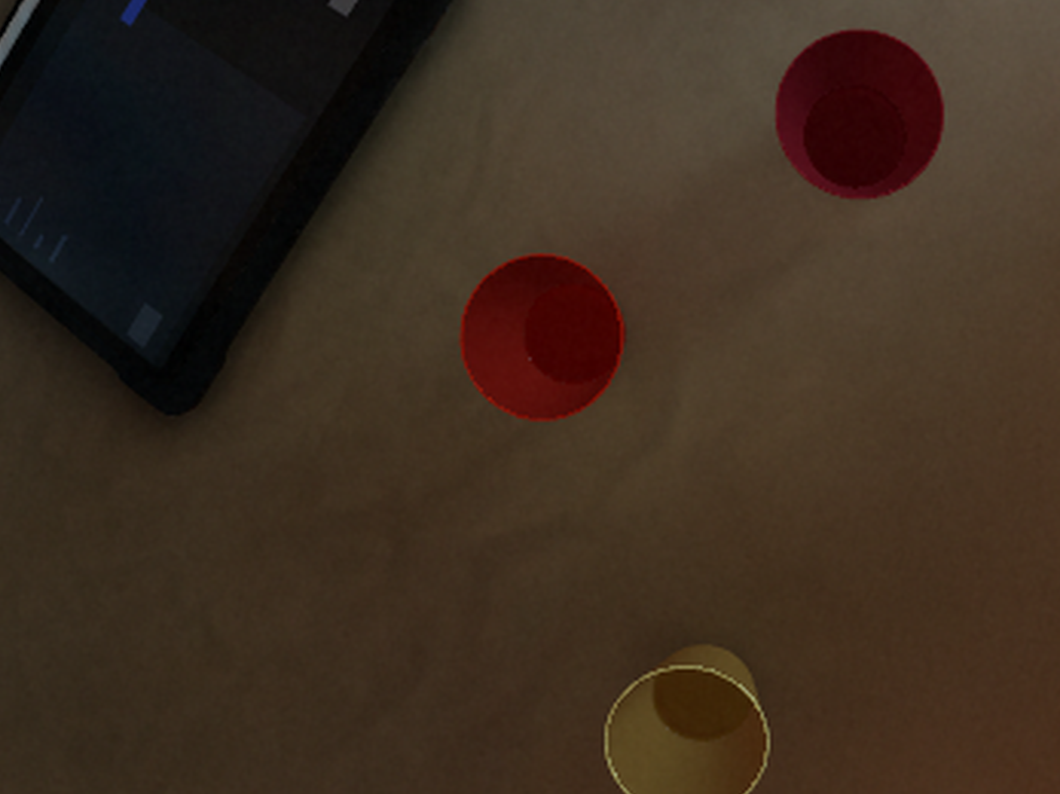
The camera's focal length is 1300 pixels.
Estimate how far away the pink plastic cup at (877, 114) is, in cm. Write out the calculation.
Physical span: about 8.1 cm
Edge pixels: (775, 114), (943, 114)
Span in the image = 943 - 775 = 168 px
Distance from the camera = focal length * physical span / span in the image = 1300 * 8.1 / 168 = 62.7 cm
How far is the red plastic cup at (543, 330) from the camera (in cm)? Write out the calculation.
Physical span: about 8.1 cm
Edge pixels: (504, 411), (578, 262)
Span in the image = sqrt((578 - 504)^2 + (411 - 262)^2) = 166 px
Distance from the camera = focal length * physical span / span in the image = 1300 * 8.1 / 166 = 63.4 cm
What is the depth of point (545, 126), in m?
0.705
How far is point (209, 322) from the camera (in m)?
0.738
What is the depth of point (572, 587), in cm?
68.3
